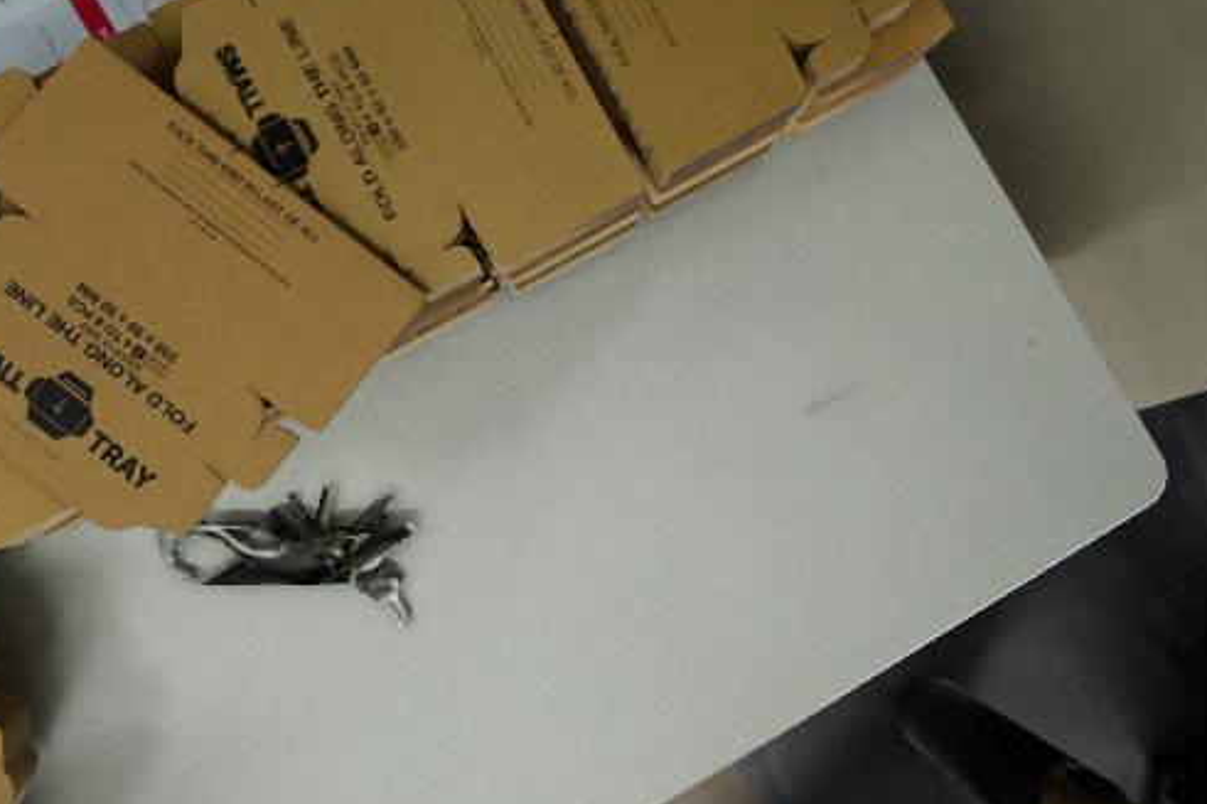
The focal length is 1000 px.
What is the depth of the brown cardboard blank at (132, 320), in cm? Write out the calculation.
True size ≈ 22.0 cm
Endpoints: (20, 466), (253, 164)
Size in the image = √((253 − 20)² + (466 − 164)²) = 381 px
Distance from the camera = focal length × true size / size in the image = 1000 × 22.0 / 381 = 57.7 cm
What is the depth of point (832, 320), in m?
0.765
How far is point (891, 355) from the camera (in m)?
0.766
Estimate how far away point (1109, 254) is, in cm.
111.2
